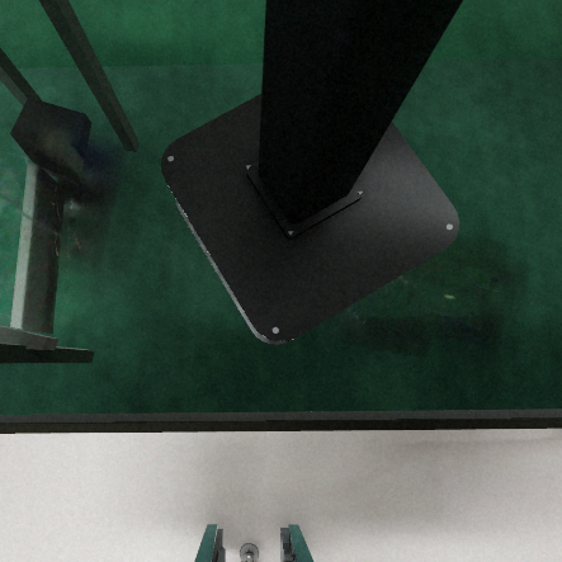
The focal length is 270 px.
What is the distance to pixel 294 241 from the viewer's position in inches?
22.27

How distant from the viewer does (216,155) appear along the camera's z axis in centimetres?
60.2

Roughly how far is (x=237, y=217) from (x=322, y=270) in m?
0.198

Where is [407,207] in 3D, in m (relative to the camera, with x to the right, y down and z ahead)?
(0.236, -0.129, 0.618)

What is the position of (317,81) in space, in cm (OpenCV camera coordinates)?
(2.8, -19.1, 32.7)

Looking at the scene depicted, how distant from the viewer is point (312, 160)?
40.7cm

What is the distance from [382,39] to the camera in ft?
0.972

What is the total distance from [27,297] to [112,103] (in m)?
0.617

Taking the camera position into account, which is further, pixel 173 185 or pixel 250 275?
pixel 173 185

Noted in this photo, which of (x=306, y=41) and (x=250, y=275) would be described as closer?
(x=306, y=41)

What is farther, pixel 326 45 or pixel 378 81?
pixel 378 81

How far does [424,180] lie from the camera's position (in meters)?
0.640

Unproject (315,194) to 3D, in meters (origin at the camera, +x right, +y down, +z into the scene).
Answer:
(0.045, -0.129, 0.495)

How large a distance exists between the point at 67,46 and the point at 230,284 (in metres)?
0.723

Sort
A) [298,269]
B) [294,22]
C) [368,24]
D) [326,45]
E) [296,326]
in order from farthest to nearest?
[298,269]
[296,326]
[294,22]
[326,45]
[368,24]

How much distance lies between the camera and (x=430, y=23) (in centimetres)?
32.1

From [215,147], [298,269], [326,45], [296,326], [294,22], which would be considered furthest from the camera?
[215,147]

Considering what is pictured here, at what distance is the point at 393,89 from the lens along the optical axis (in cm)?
37.6

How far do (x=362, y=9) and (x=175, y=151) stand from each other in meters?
0.440

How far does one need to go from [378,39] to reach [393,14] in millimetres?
16

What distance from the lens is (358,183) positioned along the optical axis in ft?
2.037

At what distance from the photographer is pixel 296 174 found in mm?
453

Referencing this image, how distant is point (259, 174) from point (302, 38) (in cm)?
27.1
